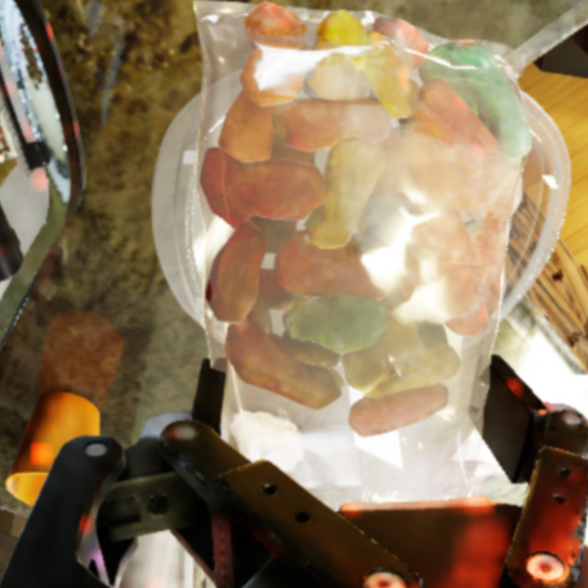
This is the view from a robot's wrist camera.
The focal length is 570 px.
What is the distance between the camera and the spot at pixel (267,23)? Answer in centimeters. Roughly 11.7cm.
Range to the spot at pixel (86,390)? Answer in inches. Its depth is about 17.5in.
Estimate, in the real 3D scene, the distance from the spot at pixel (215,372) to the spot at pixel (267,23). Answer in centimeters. I'd say 8.7cm.
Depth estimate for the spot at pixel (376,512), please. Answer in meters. Depth: 0.094m.
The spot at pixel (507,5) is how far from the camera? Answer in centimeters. Depth: 23.8cm.
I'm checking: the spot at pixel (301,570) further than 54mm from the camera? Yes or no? yes
